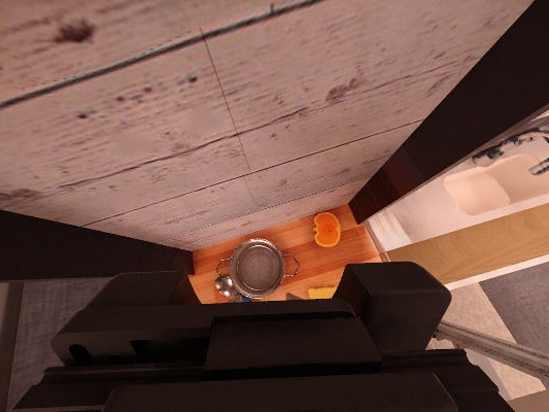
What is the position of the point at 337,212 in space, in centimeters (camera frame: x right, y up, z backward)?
(11.8, -1.4, -39.0)

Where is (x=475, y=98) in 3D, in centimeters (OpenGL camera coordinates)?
(13.2, 7.2, -14.1)

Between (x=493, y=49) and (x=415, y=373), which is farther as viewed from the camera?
(x=493, y=49)

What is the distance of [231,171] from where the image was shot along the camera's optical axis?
0.158 metres

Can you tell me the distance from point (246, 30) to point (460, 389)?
0.370 feet

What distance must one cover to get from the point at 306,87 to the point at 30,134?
0.135 meters

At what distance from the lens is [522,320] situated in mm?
781

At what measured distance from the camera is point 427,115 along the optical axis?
177 millimetres

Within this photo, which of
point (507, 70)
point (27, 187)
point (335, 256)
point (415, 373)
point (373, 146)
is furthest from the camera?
point (335, 256)

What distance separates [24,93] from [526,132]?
20.90 inches

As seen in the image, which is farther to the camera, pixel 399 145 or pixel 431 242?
pixel 431 242

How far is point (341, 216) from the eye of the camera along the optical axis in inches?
15.24

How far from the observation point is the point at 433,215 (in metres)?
0.360

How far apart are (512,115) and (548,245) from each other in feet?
1.717

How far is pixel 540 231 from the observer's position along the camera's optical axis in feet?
1.457

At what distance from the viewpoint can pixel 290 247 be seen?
37.1 centimetres

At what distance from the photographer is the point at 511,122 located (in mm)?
129
